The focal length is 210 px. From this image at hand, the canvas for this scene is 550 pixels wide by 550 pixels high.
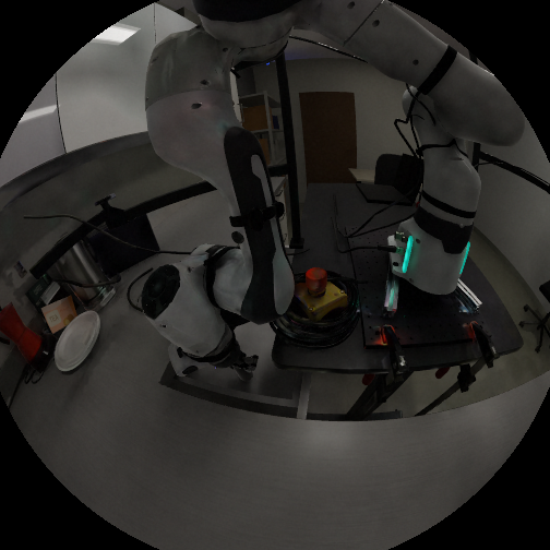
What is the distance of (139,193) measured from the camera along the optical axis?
34.93 inches

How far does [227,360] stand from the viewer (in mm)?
349

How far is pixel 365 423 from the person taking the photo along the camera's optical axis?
9.45 inches

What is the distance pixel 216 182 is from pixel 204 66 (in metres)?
0.140

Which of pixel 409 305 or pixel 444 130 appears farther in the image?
pixel 409 305

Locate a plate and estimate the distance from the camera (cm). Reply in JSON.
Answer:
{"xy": [66, 349], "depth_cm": 37.2}

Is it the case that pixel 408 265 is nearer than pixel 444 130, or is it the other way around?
pixel 444 130

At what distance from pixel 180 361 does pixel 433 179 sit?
519 millimetres

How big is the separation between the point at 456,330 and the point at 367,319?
0.196 metres

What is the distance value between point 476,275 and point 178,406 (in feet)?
2.618

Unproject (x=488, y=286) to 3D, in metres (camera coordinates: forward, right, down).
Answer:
(0.347, 0.593, 0.032)

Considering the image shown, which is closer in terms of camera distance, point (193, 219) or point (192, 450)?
point (192, 450)

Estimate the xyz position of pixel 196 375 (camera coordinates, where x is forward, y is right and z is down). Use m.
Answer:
(0.530, -0.232, 0.301)

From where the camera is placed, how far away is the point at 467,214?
213 mm

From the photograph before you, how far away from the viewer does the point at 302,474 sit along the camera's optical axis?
193 millimetres

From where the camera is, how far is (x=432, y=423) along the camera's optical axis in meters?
0.202

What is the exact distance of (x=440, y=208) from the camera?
24.1cm

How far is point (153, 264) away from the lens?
69.2 centimetres
